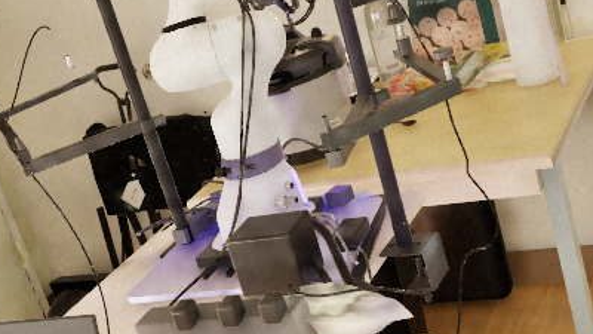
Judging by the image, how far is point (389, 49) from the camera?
301.1cm

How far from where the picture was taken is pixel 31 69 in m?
3.800

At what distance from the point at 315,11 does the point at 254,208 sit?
147.5cm

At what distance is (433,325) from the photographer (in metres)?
3.274

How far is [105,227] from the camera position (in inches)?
147.46

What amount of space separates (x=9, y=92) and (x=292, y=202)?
2.205 m

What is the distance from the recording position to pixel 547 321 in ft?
10.184

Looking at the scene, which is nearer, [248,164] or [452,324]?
[248,164]

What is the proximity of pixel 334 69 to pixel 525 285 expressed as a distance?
47.37 inches

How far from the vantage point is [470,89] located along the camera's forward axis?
276.4 centimetres

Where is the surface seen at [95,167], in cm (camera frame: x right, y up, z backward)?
(-70.8, 0.0, -368.7)

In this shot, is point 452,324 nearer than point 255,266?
No

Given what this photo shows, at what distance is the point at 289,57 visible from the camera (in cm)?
250.0

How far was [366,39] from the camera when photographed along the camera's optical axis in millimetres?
3244

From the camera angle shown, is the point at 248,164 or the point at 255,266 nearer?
the point at 255,266

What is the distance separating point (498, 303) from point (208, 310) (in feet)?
6.178

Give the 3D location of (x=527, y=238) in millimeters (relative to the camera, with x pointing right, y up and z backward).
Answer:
(718, -222, -3296)
